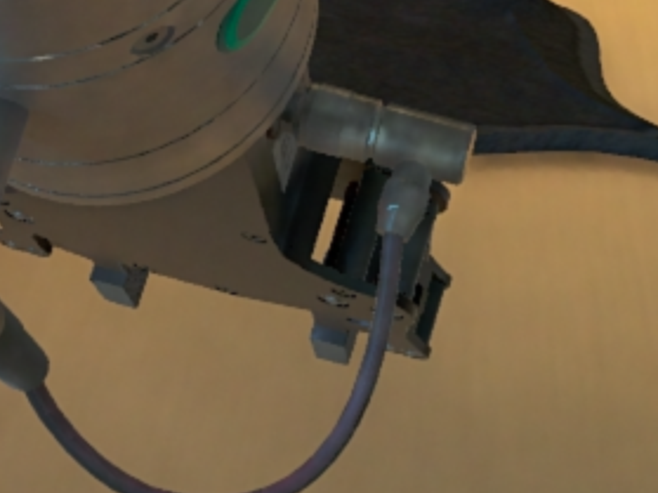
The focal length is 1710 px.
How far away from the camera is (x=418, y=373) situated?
54.2cm

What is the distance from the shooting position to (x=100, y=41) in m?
0.18

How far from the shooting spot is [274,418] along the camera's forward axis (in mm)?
514

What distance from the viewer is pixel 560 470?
1.643ft

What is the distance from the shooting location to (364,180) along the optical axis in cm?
30.3

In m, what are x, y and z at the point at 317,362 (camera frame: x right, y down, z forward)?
(-0.004, 0.037, 0.544)

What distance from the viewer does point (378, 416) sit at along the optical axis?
1.703 feet

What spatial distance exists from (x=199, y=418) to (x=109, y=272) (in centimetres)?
15.3

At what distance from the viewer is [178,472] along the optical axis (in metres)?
0.49

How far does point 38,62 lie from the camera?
0.18 metres

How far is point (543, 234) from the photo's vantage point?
2.068 ft

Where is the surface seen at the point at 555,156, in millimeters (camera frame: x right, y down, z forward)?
(91, -36, 689)

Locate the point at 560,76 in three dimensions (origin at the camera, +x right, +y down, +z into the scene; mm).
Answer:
(98, -72, 733)
